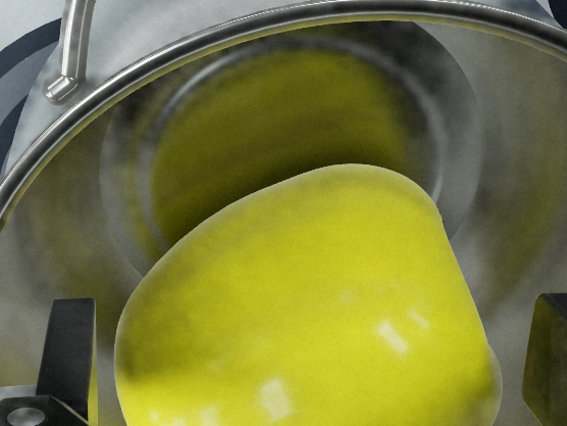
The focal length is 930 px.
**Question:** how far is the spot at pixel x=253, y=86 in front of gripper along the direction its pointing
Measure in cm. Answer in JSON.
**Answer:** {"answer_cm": 2.2}

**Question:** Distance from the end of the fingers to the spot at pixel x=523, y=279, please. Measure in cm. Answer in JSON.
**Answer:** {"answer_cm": 5.8}

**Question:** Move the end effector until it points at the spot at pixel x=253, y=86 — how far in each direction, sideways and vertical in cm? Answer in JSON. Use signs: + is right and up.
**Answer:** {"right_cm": -0.9, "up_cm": 4.0}

